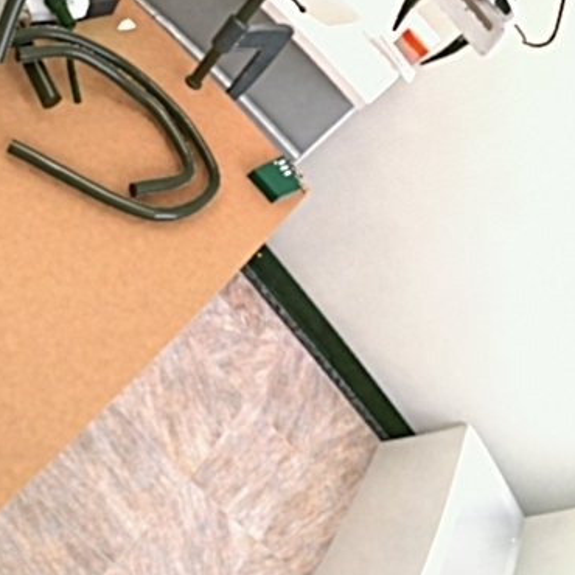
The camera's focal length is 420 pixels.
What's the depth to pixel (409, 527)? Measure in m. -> Around 1.118 m
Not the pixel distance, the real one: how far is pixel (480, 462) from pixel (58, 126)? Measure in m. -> Around 1.568 m
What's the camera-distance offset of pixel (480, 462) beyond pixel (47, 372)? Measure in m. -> Around 1.135 m
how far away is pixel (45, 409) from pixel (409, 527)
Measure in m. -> Around 1.257 m
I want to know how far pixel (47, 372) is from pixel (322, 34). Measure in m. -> Around 0.486 m
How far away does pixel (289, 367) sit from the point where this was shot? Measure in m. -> Around 1.395 m
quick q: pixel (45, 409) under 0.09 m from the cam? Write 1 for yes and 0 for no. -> 0
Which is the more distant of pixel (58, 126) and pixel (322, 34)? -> Pixel (322, 34)
